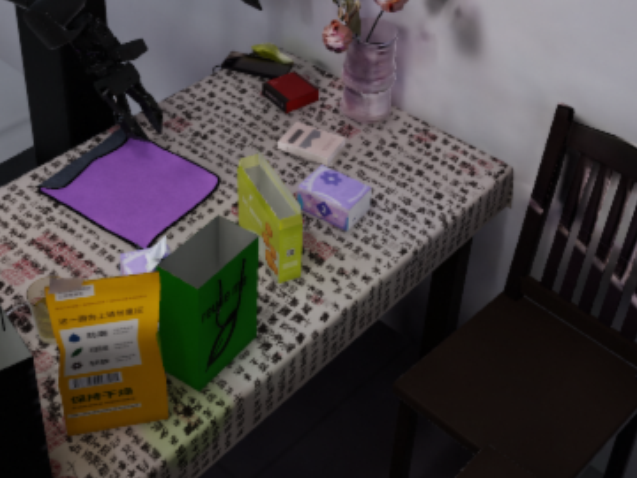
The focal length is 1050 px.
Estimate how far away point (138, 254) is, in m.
2.02
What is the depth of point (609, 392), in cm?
228.6
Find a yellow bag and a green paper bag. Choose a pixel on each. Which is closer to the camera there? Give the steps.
Yellow bag: at (122, 337), depth: about 164.9 cm
Green paper bag: at (206, 277), depth: about 187.9 cm
Depths: 164.9 < 187.9
Answer: yellow bag
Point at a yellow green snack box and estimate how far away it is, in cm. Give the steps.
Location: (262, 185)
Edge pixels: (238, 165), (300, 263)
Span in the image = sqrt((300 - 238)^2 + (263 - 165)^2) = 116 px
Real span: about 23.0 cm
Depth = focal length * real span / span in the image = 1050 * 23.0 / 116 = 208.2 cm
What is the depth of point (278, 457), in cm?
261.6
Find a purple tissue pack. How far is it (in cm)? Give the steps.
Location: (351, 195)
Edge pixels: (302, 182), (366, 212)
Span in the image = sqrt((366 - 302)^2 + (212 - 182)^2) = 71 px
Real span: about 15.0 cm
Depth = focal length * real span / span in the image = 1050 * 15.0 / 71 = 221.8 cm
